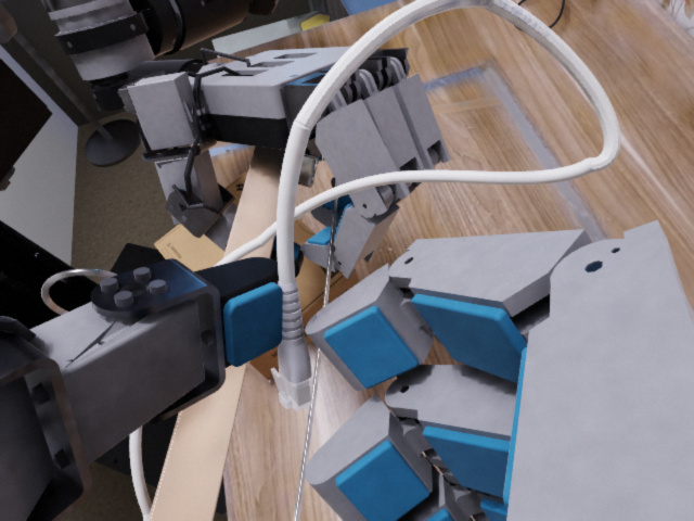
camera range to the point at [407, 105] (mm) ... 287
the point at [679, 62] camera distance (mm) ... 625
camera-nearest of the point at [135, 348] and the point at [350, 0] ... point at [135, 348]
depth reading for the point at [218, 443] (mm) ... 221
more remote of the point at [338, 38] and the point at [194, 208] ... point at [338, 38]
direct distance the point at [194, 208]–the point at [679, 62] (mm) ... 683
